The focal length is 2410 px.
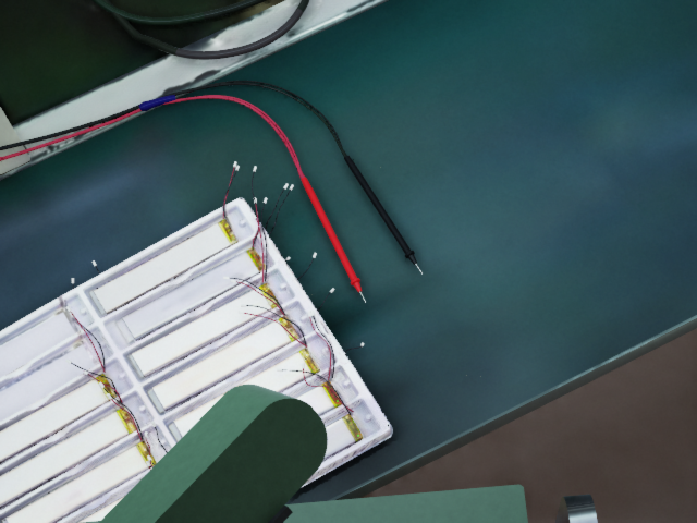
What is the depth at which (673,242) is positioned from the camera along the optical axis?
2060mm

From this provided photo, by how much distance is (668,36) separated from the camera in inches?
84.21

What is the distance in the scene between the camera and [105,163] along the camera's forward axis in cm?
209.0

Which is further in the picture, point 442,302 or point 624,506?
point 624,506

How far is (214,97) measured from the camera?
83.16 inches

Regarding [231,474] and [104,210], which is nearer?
[231,474]

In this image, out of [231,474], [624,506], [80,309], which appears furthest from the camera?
[624,506]

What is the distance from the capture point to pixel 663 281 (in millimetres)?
2045

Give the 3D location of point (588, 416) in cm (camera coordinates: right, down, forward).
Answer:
(27.9, 18.0, 279.2)

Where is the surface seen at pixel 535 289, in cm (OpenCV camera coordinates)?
(15.9, 2.4, 204.3)

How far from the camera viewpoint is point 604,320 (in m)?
2.031

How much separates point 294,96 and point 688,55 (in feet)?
1.152

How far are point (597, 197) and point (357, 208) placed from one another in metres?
0.207

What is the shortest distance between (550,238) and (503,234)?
0.040 m

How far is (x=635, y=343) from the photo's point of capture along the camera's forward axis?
2023mm

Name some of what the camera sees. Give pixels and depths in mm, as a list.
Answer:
- white plastic cell tray (25, 392): 1992 mm
- black test probe (353, 166): 2081 mm

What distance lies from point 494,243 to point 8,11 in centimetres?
49.2

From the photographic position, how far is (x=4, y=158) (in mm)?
2087
